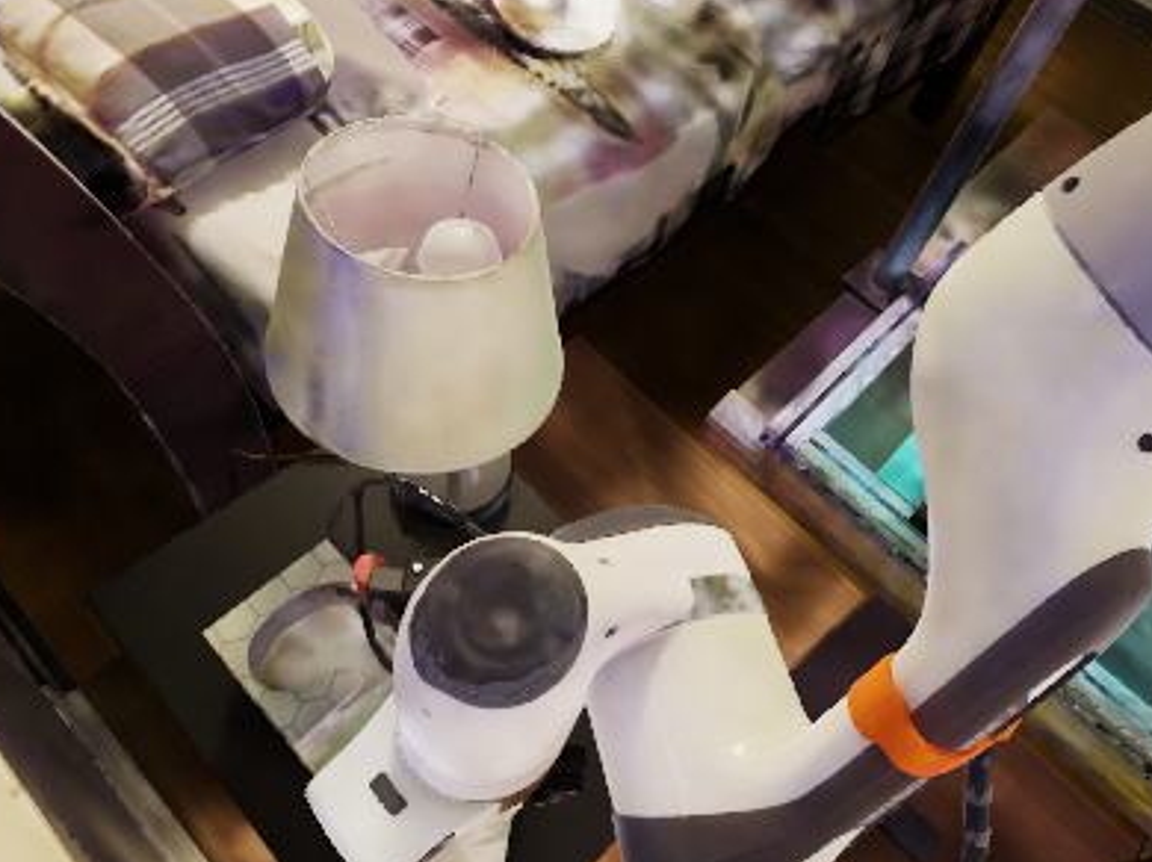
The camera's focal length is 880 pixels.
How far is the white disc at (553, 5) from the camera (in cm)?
142.2
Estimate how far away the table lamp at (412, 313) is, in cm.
61.0
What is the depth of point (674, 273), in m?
2.03
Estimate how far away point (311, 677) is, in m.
0.66
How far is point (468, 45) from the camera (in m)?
1.33
